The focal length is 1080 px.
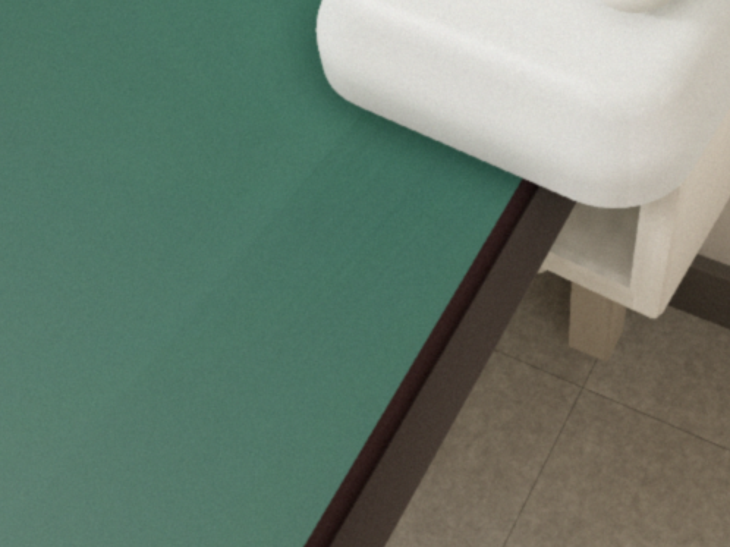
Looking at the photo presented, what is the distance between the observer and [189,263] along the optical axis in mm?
186

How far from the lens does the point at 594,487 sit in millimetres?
926

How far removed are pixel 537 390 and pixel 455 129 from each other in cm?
81.8

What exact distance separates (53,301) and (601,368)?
0.85m

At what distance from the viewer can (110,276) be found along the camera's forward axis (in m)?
0.19

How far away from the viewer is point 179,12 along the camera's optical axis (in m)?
0.22

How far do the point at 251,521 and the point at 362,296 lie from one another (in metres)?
0.04

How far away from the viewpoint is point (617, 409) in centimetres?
96.0

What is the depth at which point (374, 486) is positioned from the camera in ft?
0.54

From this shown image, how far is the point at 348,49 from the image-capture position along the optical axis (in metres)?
0.19

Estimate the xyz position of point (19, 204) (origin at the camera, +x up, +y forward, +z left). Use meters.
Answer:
(0.013, 0.198, 0.062)

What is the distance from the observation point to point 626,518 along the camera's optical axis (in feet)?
2.98

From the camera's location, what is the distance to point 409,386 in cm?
16.8

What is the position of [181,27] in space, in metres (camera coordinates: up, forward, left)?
(0.050, 0.217, 0.037)

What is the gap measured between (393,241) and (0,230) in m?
0.07

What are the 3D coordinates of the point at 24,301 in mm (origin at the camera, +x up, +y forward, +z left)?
(-5, 186, 58)
